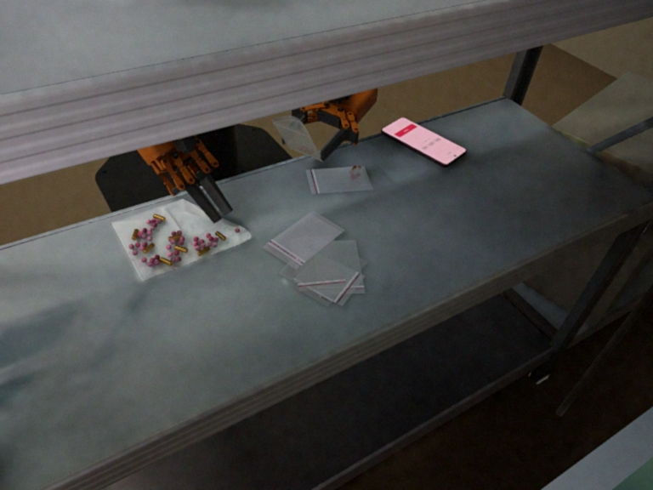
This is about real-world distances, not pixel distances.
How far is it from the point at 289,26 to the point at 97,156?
15.8cm

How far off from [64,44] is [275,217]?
540mm

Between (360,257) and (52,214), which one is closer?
(360,257)

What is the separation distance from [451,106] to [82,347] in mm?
2101

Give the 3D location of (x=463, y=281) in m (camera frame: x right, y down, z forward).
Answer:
(0.202, 0.053, 0.788)

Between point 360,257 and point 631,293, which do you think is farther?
point 631,293

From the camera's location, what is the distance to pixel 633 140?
116.5 cm

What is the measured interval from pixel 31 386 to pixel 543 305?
1.207 m

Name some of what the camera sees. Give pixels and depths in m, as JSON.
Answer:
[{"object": "empty zip bag", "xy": [311, 236], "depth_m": 0.825}, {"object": "phone", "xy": [436, 154], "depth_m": 1.000}, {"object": "clear zip bag", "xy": [298, 134], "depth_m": 0.834}, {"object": "filled zip bag", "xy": [337, 179], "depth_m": 0.935}]

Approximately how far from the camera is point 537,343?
4.332 ft

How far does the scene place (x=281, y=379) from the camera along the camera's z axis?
2.142 feet

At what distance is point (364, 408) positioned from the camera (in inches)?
45.93

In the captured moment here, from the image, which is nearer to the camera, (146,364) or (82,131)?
(82,131)

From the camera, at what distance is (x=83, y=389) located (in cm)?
62.8

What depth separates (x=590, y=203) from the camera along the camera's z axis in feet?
3.075

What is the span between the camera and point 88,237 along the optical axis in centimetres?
80.4

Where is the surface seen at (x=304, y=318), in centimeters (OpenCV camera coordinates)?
(-2.9, 9.9, 72.1)

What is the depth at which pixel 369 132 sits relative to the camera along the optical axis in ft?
7.332
